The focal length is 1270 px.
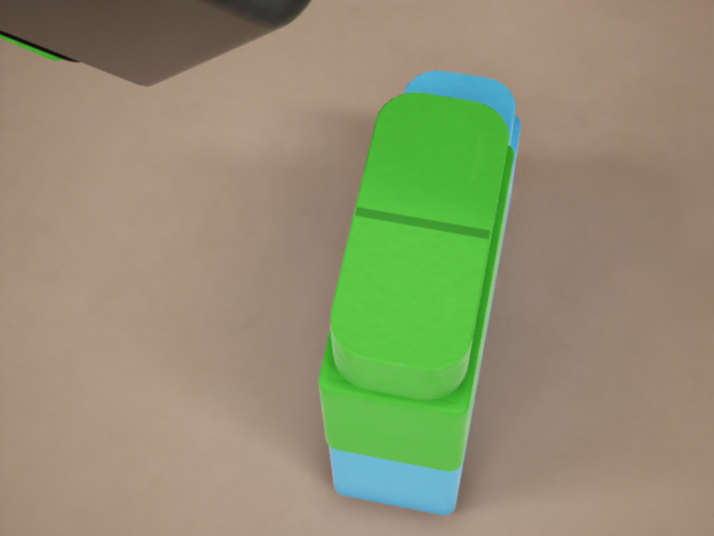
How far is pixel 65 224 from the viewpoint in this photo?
349 millimetres

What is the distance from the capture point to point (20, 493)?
1.042ft

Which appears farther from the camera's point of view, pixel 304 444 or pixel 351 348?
pixel 304 444

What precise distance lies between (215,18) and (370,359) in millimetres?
162

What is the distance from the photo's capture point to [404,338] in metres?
0.231

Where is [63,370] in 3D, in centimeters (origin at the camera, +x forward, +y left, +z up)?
(33.1, 7.7, -2.7)

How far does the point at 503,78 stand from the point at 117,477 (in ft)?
0.509

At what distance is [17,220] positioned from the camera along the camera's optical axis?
1.150 feet

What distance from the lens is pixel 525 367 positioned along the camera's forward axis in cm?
32.8

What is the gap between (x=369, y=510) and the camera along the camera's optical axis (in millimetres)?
313

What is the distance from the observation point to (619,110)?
359 mm

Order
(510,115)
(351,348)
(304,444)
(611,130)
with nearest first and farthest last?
(351,348) → (510,115) → (304,444) → (611,130)

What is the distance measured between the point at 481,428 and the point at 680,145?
0.330 feet

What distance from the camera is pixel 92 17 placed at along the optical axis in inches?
3.41

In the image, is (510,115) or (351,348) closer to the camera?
(351,348)

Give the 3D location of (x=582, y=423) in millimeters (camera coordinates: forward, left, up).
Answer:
(321, -57, -39)

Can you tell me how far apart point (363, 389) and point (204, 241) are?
114 mm
